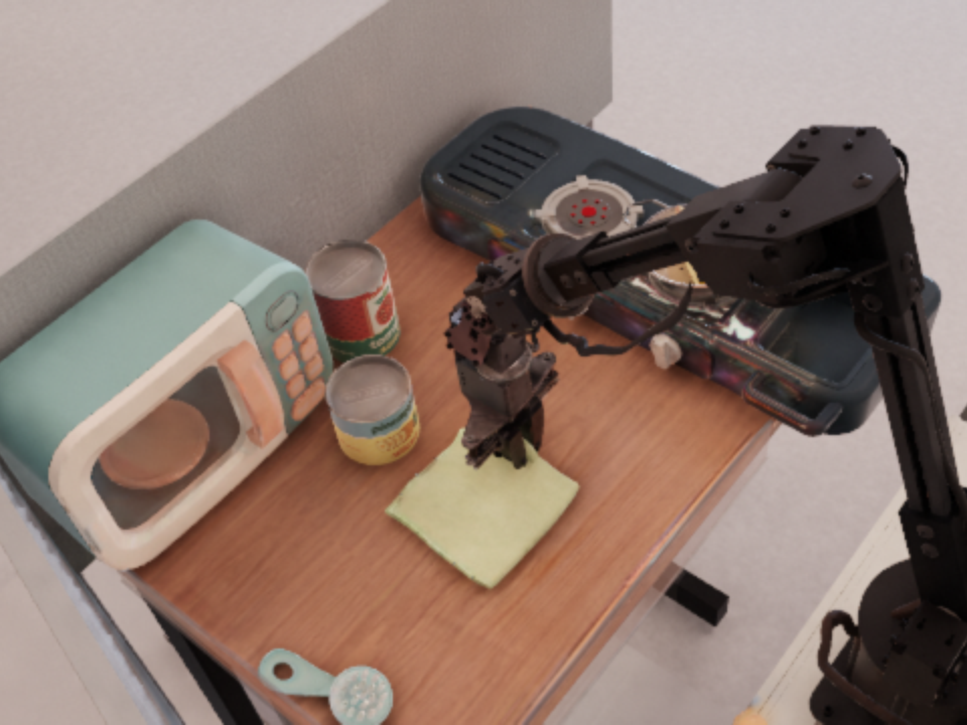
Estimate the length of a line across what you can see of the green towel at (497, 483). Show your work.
Physical size ≈ 10.4 cm
Opposite edges: (439, 553), (530, 445)
Size in the image = √((530 − 439)² + (553 − 445)²) = 141 px
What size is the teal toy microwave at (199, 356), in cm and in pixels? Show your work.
Physical size ≈ 24.0 cm
Opposite edges: (32, 497), (303, 271)
Size in the image = √((303 − 32)² + (497 − 271)²) = 353 px
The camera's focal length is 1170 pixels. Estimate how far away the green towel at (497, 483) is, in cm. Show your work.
Distance = focal length × physical size ÷ size in the image = 1170 × 10.4 ÷ 141 = 86.3 cm
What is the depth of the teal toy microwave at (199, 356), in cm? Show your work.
Distance = focal length × physical size ÷ size in the image = 1170 × 24.0 ÷ 353 = 79.5 cm
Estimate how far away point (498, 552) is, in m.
0.839
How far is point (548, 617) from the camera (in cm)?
81.3
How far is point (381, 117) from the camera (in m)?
1.018
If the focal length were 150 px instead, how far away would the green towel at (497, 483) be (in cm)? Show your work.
Distance = focal length × physical size ÷ size in the image = 150 × 10.4 ÷ 141 = 11.1 cm
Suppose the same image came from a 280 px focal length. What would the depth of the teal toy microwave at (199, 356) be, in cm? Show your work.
Distance = focal length × physical size ÷ size in the image = 280 × 24.0 ÷ 353 = 19.0 cm
